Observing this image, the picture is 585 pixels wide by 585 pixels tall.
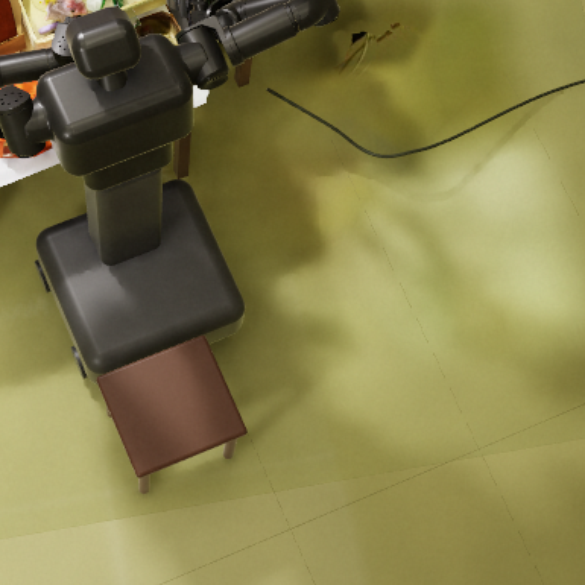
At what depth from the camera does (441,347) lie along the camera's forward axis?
194.53 inches

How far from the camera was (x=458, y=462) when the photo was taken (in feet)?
15.865

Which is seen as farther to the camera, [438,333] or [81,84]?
[438,333]

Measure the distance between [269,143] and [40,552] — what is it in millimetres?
1410

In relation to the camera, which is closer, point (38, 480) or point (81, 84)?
point (81, 84)

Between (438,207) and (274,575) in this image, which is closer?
(274,575)

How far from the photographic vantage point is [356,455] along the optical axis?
15.805 feet

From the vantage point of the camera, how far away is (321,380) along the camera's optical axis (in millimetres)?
4879

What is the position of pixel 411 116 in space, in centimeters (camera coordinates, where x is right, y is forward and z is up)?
(36.5, 516.7, 54.2)

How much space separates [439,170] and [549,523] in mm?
1118

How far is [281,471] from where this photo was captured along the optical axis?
4784 millimetres

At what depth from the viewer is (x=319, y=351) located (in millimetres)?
4906

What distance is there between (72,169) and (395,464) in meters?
1.458

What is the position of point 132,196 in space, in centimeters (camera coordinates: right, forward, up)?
(-40.4, 424.1, 24.2)

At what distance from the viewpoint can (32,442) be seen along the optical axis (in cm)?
475.1

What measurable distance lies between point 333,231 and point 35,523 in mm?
1233

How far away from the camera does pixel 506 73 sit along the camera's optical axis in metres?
5.240

